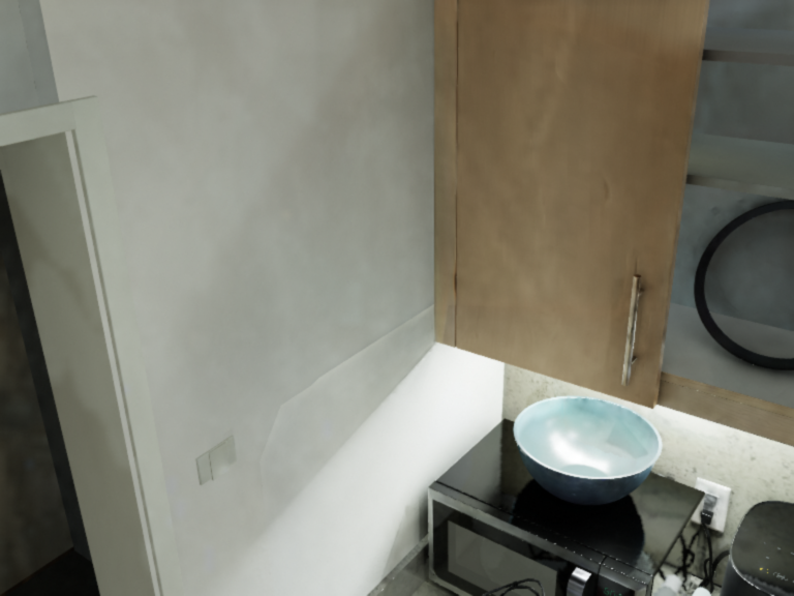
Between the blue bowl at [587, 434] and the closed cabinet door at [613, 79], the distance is 84 centimetres.
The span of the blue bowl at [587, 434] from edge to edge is 29 centimetres.
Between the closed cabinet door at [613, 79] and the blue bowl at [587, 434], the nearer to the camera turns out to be the closed cabinet door.
